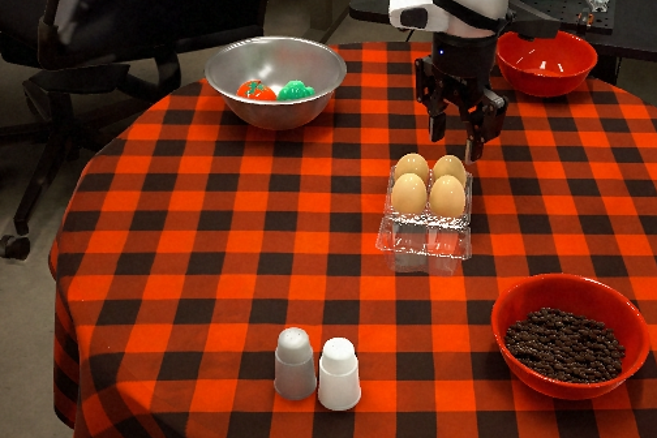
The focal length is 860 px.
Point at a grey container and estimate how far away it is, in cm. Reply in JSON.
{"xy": [296, 351], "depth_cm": 82.5}
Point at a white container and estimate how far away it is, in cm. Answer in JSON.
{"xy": [348, 391], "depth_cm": 84.3}
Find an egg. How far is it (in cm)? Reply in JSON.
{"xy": [407, 201], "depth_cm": 105.1}
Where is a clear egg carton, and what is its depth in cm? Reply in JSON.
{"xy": [407, 232], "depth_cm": 104.8}
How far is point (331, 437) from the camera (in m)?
0.830
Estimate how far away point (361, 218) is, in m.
1.092
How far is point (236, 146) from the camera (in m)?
1.199
